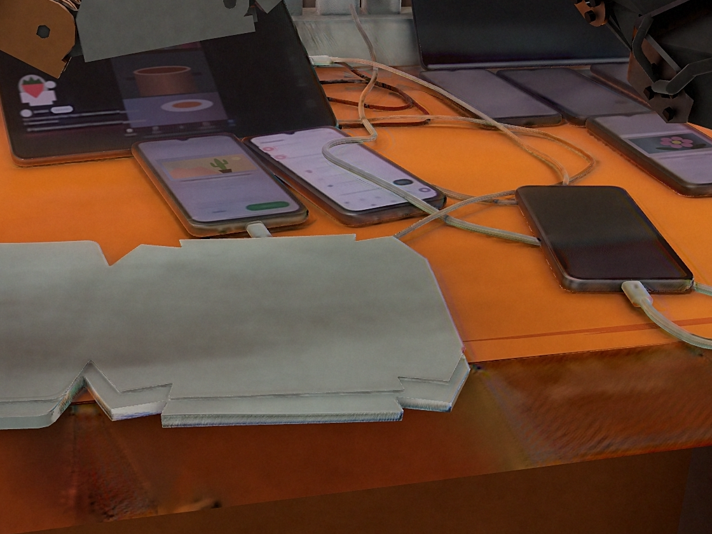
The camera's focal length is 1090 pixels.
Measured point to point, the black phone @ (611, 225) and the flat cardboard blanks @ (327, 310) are 224 millimeters apart.
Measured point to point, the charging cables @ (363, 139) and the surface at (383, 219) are 129 millimeters apart.
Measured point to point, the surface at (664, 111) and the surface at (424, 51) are 767 millimeters apart.
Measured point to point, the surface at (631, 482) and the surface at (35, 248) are 1111 millimeters apart.
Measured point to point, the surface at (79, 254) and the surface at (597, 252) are 308 millimeters apart.
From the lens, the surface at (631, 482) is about 1534 millimeters away.
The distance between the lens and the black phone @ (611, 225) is 700 millimeters.
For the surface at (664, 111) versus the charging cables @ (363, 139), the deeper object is the charging cables @ (363, 139).
